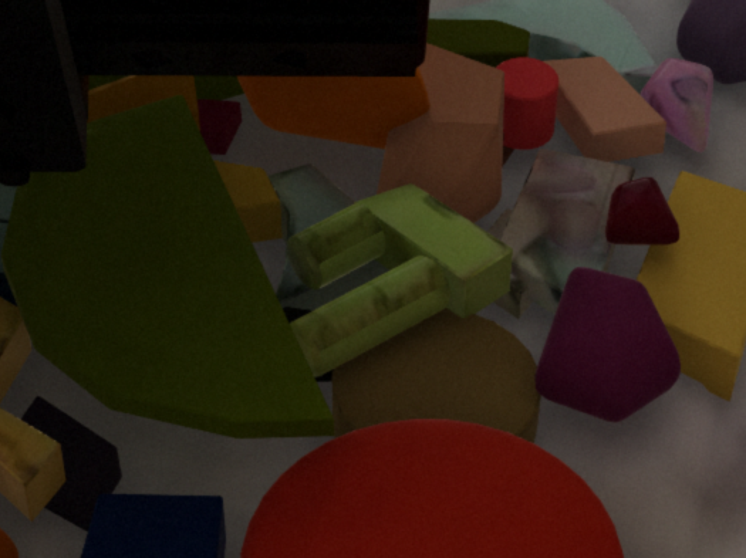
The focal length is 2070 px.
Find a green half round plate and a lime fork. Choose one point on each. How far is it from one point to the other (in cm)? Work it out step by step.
Green half round plate: pixel (225, 359), depth ~ 26.0 cm
Lime fork: pixel (405, 232), depth ~ 28.4 cm
Gap in the image plane ~ 2.9 cm
Depth gap = 28.4 - 26.0 = 2.4 cm
Straight-line distance = sqrt(gap in the image plane**2 + depth gap**2) = sqrt(2.9**2 + 2.4**2) = 3.8 cm
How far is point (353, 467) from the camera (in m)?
0.257
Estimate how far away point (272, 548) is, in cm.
25.0
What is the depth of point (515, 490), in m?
0.255
